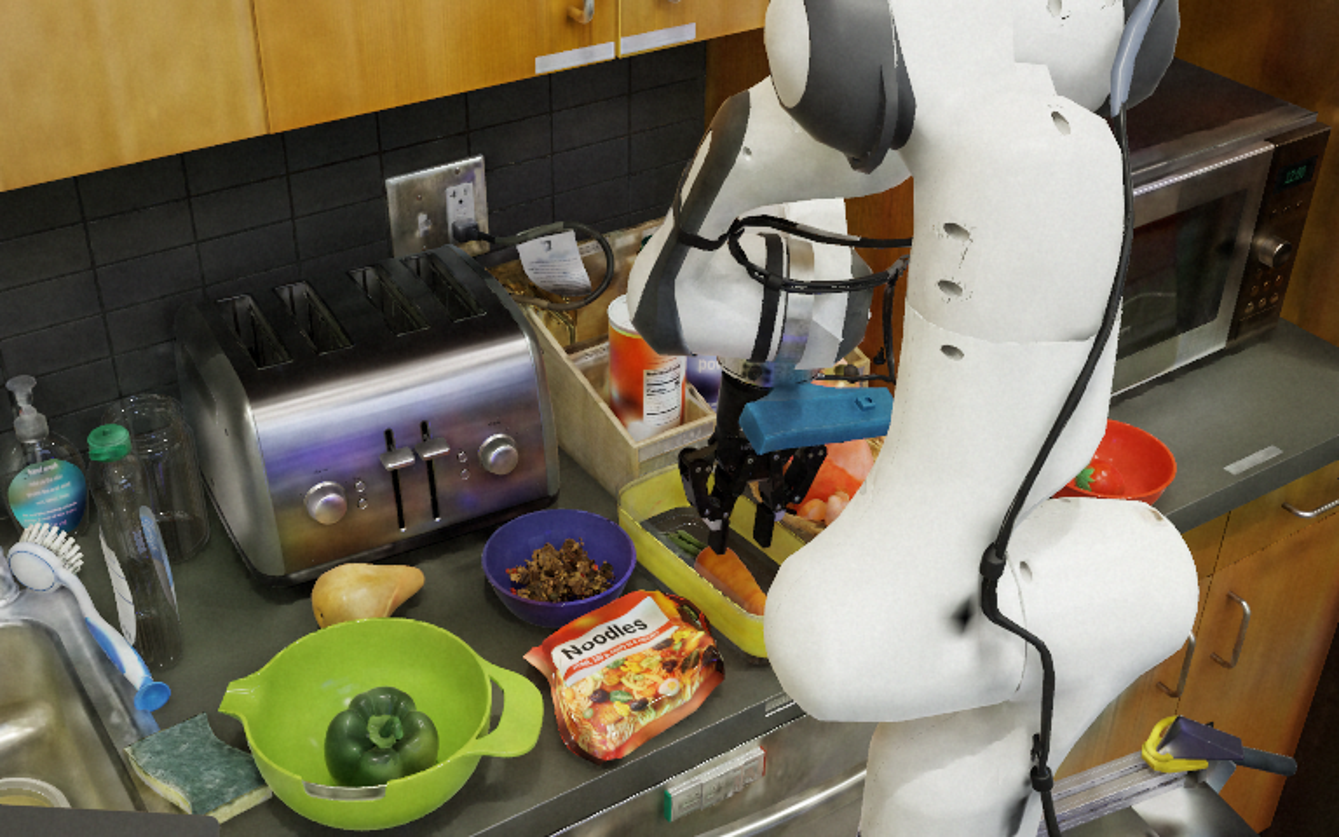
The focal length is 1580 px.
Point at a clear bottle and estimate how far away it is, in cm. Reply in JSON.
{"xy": [149, 612], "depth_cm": 132.5}
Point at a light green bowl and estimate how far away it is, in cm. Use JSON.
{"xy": [299, 721], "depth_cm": 128.0}
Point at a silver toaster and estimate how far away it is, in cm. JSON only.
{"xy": [450, 424], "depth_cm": 143.9}
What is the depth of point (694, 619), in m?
1.38
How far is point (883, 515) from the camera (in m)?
0.85
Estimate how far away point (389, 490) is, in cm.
143.3
